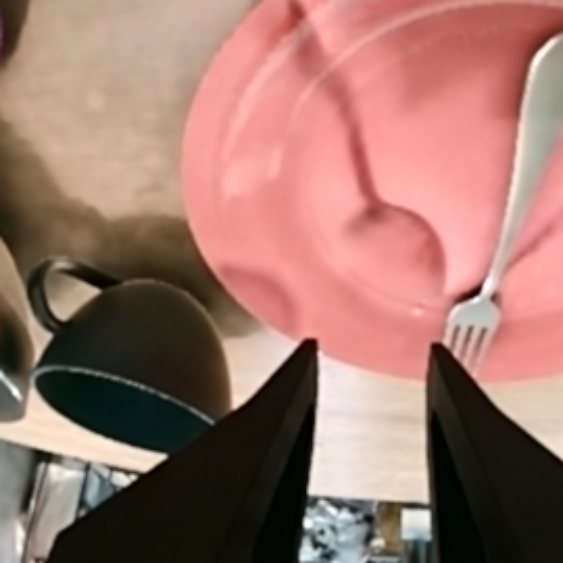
* **the dark teal cup at pixel <153, 372> camera depth:** 19.3 cm
* **the spot at pixel <326, 96> camera depth:** 14.9 cm
* **the spot at pixel <194, 107> camera depth:** 13.9 cm
* **the spot at pixel <343, 340> camera depth:** 23.7 cm
* **the spot at pixel <188, 245> camera depth:** 22.7 cm
* **the spot at pixel <434, 497> camera depth:** 9.2 cm
* **farther from viewpoint the spot at pixel <553, 44> vs the spot at pixel <55, 67>:** the spot at pixel <55, 67>
* **the spot at pixel <326, 96> / the dark teal cup at pixel <153, 372> distance:** 12.0 cm
